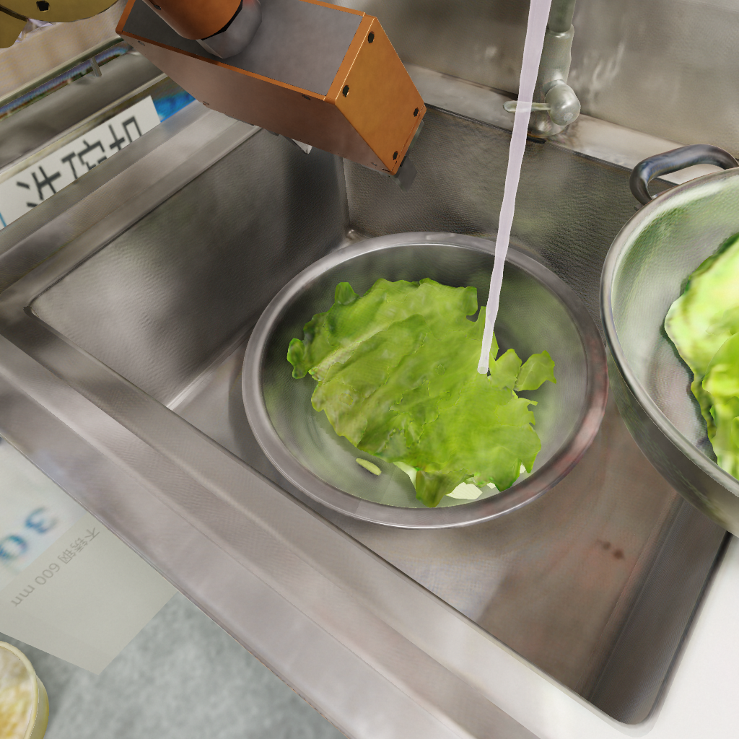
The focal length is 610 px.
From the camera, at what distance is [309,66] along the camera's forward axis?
0.944ft

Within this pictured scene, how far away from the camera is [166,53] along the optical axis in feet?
1.088

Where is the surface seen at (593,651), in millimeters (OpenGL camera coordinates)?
(188, -236, -510)

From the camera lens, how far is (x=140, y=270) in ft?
1.875

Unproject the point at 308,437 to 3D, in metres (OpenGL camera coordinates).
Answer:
(-0.065, -0.072, -0.647)

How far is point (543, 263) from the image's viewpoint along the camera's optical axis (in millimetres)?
671

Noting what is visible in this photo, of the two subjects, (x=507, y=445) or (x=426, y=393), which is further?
(x=426, y=393)

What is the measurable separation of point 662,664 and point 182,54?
16.08 inches

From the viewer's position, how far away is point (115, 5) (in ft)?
1.961

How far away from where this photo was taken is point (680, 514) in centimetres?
54.7

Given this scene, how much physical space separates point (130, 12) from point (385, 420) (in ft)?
1.315

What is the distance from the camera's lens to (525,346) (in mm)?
689

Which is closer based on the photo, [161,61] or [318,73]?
[318,73]

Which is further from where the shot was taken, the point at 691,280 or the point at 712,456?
the point at 691,280

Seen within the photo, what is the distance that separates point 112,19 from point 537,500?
0.633m

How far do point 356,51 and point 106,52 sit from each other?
0.456m

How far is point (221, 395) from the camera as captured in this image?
69.6 cm

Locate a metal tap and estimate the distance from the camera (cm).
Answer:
(556, 24), 49.7 cm
